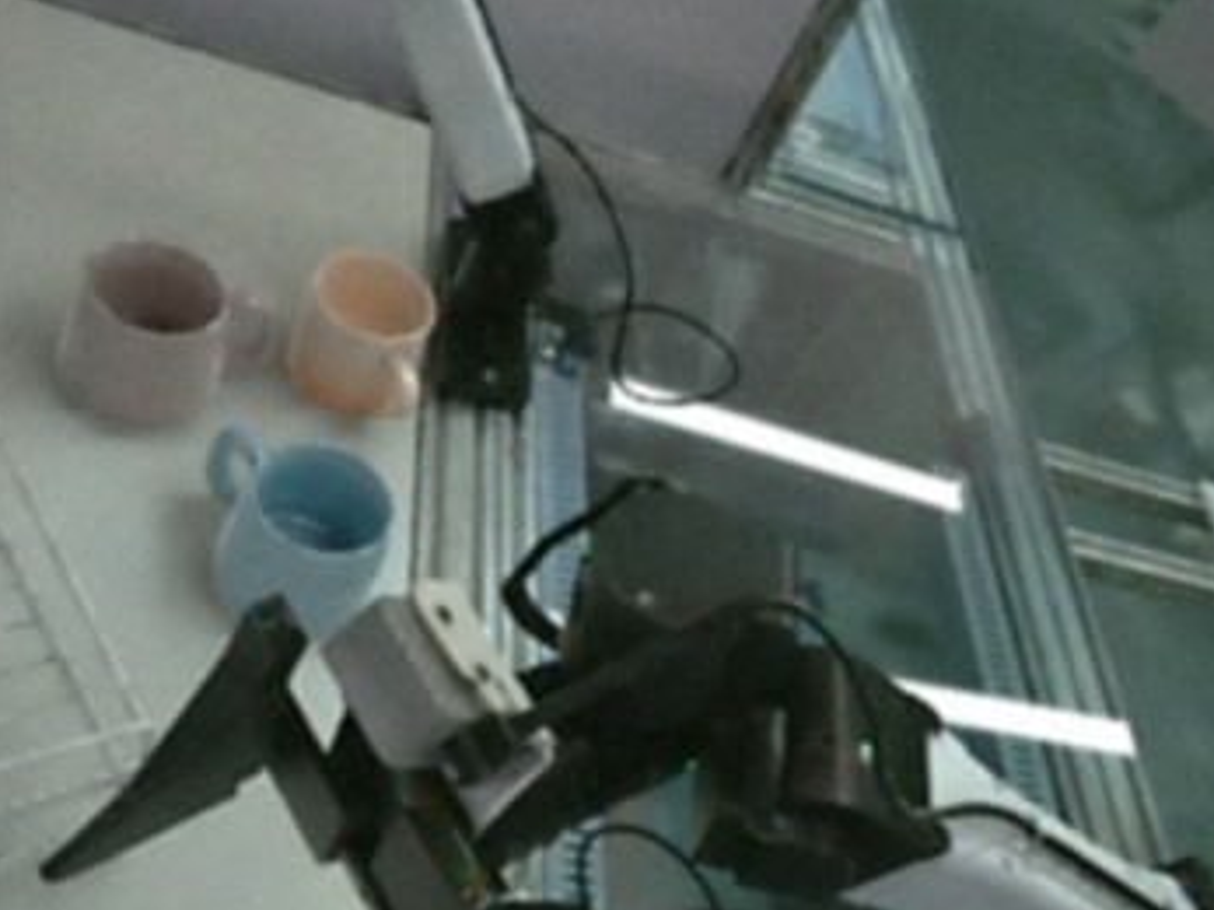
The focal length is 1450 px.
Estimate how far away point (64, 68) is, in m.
1.158
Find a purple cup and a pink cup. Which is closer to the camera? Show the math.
Purple cup: pixel (124, 369), depth ~ 92.8 cm
Pink cup: pixel (386, 306), depth ~ 107.0 cm
Depths: 92.8 < 107.0
Closer to the camera: purple cup
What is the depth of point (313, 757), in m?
0.472
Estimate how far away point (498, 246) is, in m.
1.053
